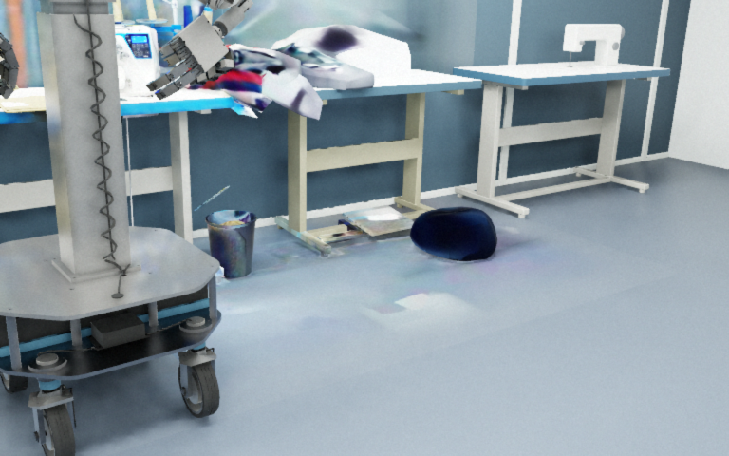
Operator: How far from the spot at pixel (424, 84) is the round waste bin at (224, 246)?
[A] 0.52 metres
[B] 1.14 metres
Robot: [B] 1.14 metres
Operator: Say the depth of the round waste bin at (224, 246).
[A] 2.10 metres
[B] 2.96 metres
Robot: [B] 2.96 metres
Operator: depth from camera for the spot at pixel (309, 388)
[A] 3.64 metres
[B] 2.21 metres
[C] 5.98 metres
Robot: [B] 2.21 metres
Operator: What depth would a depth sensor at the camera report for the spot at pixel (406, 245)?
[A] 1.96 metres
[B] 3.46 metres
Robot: [B] 3.46 metres
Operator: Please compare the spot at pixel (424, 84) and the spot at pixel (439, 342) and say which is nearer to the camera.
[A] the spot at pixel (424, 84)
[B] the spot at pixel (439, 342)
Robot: [B] the spot at pixel (439, 342)
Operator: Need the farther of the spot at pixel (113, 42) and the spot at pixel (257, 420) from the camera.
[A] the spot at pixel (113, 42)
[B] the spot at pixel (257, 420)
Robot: [B] the spot at pixel (257, 420)
